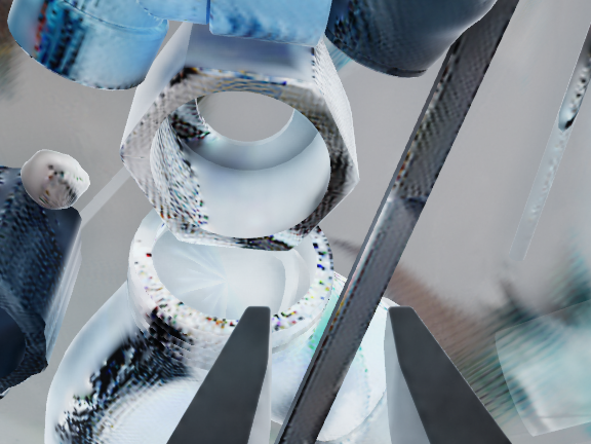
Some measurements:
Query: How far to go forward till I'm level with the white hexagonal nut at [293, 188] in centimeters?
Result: 5.2
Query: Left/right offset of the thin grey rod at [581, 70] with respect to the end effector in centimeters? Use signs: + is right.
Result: 5.8
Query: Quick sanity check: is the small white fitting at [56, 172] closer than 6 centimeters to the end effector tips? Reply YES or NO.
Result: NO.
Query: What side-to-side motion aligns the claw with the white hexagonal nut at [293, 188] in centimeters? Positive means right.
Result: -0.6
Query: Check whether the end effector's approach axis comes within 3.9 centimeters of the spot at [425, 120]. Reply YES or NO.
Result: YES.
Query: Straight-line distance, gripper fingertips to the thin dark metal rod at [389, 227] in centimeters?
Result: 4.2
